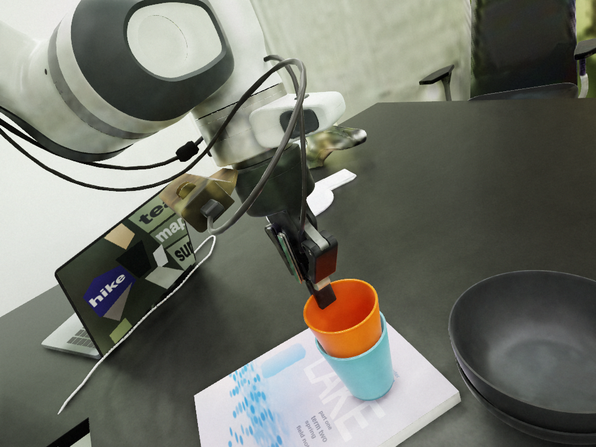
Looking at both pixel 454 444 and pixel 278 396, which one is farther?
pixel 278 396

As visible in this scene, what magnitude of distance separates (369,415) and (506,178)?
0.551m

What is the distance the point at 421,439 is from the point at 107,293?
0.558m

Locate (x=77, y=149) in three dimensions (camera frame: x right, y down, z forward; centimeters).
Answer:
(-18.5, -6.2, 33.3)

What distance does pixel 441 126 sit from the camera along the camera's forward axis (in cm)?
110.2

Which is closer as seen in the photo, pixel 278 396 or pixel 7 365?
pixel 278 396

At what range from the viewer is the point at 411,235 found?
716 mm

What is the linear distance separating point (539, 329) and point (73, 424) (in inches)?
26.00

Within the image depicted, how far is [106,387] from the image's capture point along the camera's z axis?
2.154 feet

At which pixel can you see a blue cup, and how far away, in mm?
[376,362], 401 mm

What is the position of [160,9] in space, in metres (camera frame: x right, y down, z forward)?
(-0.088, -0.137, 0.254)

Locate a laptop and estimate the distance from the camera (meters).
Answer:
(113, 307), 0.722 meters

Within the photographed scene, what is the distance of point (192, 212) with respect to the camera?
285mm

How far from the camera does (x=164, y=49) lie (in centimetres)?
25.6

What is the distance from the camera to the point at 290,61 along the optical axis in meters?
0.225

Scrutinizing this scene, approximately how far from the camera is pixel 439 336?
508mm

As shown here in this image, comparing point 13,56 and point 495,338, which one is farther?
point 495,338

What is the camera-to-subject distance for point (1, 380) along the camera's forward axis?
0.788 metres

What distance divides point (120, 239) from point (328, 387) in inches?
17.85
